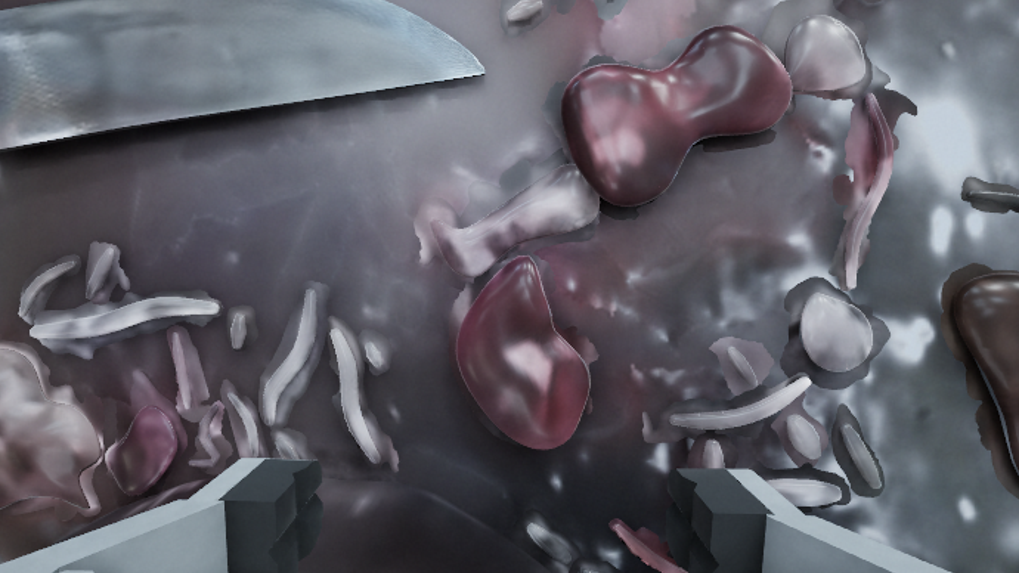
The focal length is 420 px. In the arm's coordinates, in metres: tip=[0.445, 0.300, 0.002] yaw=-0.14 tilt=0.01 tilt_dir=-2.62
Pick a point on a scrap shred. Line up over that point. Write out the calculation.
Scrap shred: pixel (877, 110)
Spot straight below the gripper: (498, 381)
Error right in the image: about 0.141 m
Error up in the image: about 0.105 m
Image right, in the arm's axes = (cos(yaw), sin(yaw)) = (cos(-0.14), sin(-0.14)) = (0.990, -0.140)
Image up, in the arm's axes = (-sin(yaw), cos(yaw)) = (0.140, 0.990)
Move = error right * image right + error up * image up = 0.141 * (0.990, -0.140) + 0.105 * (0.140, 0.990) = (0.154, 0.084) m
New position = tip + move = (0.445, 0.300) + (0.154, 0.084) = (0.599, 0.384) m
Length of the move = sqrt(0.154^2 + 0.084^2) = 0.175 m
Lined up before the move (within 0.02 m)? 0.175 >= 0.02, so no
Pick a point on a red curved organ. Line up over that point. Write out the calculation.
Red curved organ: pixel (517, 374)
Spot straight below the gripper: (498, 381)
Error right in the image: about 0.008 m
Error up in the image: about 0.003 m
Image right, in the arm's axes = (cos(yaw), sin(yaw)) = (cos(-0.14), sin(-0.14)) = (0.990, -0.140)
Image up, in the arm's axes = (-sin(yaw), cos(yaw)) = (0.140, 0.990)
Move = error right * image right + error up * image up = 0.008 * (0.990, -0.140) + 0.003 * (0.140, 0.990) = (0.008, 0.002) m
New position = tip + move = (0.445, 0.300) + (0.008, 0.002) = (0.453, 0.302) m
Length of the move = sqrt(0.008^2 + 0.002^2) = 0.008 m
Lined up before the move (within 0.02 m)? 0.008 < 0.02, so yes
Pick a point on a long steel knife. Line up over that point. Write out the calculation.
Long steel knife: pixel (200, 74)
Spot straight below the gripper: (498, 381)
Error right in the image: about -0.116 m
Error up in the image: about 0.117 m
Image right, in the arm's axes = (cos(yaw), sin(yaw)) = (cos(-0.14), sin(-0.14)) = (0.990, -0.140)
Image up, in the arm's axes = (-sin(yaw), cos(yaw)) = (0.140, 0.990)
Move = error right * image right + error up * image up = -0.116 * (0.990, -0.140) + 0.117 * (0.140, 0.990) = (-0.098, 0.132) m
New position = tip + move = (0.445, 0.300) + (-0.098, 0.132) = (0.347, 0.432) m
Length of the move = sqrt((-0.098)^2 + 0.132^2) = 0.164 m
Lined up before the move (within 0.02 m)? 0.164 >= 0.02, so no
